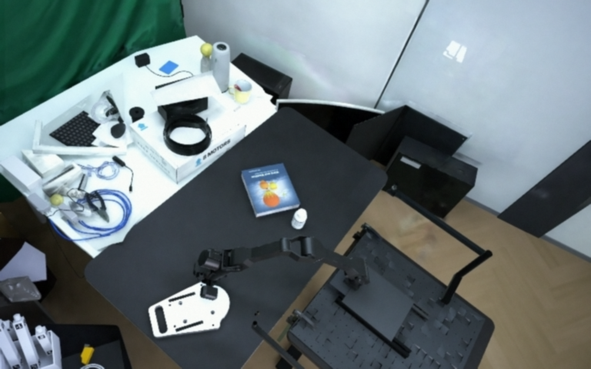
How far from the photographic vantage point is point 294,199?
5.969 feet

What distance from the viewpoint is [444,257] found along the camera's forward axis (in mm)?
2740

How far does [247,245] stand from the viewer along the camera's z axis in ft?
5.559

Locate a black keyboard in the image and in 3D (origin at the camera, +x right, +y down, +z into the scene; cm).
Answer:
(75, 130), at (-99.3, -24.5, 182.4)

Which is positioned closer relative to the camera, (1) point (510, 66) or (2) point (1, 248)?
(2) point (1, 248)

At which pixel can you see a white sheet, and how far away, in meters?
(193, 91), 1.817 meters

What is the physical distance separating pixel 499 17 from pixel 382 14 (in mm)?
621

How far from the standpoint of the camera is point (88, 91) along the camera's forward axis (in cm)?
203.0

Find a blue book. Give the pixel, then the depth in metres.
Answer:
(264, 194), 1.802 metres

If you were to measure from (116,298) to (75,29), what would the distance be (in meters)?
1.271

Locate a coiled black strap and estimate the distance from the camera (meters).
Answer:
(171, 124), 1.770 meters

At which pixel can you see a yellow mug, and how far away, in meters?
(241,84), 2.176 meters

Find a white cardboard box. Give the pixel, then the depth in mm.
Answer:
(149, 135), 1809 mm

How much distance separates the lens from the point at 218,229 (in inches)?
67.35

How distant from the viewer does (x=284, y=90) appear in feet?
8.893

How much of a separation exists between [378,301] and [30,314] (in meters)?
1.491

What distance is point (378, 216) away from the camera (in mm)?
2825

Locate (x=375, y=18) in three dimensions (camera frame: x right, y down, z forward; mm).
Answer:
(476, -981, 2386)

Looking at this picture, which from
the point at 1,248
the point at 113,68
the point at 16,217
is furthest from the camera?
the point at 16,217

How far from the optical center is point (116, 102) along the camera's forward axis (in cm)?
200.8

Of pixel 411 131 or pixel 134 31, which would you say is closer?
pixel 134 31

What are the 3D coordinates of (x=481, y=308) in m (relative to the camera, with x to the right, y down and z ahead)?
(1.185, 0.792, 2.573)

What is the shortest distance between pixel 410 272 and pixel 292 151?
808mm
